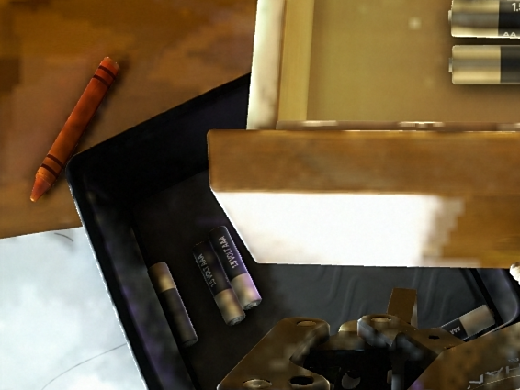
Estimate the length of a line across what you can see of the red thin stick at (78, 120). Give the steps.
Physical size ≈ 8.7 cm
Edges: (32, 200), (114, 60)
Size in the image = √((114 - 32)² + (200 - 60)²) = 162 px
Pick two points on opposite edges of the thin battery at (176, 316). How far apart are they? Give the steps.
Physical size ≈ 4.4 cm
Edges: (155, 263), (189, 346)
Size in the image = √((189 - 155)² + (346 - 263)²) = 90 px
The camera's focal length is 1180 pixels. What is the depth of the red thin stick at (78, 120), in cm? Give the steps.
Depth = focal length · physical size / size in the image = 1180 · 8.7 / 162 = 63.4 cm
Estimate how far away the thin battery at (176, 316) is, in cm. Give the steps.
Depth = focal length · physical size / size in the image = 1180 · 4.4 / 90 = 57.7 cm
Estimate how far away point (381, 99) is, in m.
0.425
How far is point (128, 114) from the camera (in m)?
0.631
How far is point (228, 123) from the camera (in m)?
0.587
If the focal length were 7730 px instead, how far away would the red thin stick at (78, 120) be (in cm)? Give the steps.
Depth = focal length · physical size / size in the image = 7730 · 8.7 / 162 = 415.1 cm
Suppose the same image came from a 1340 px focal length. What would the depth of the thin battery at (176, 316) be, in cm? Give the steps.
Depth = focal length · physical size / size in the image = 1340 · 4.4 / 90 = 65.5 cm
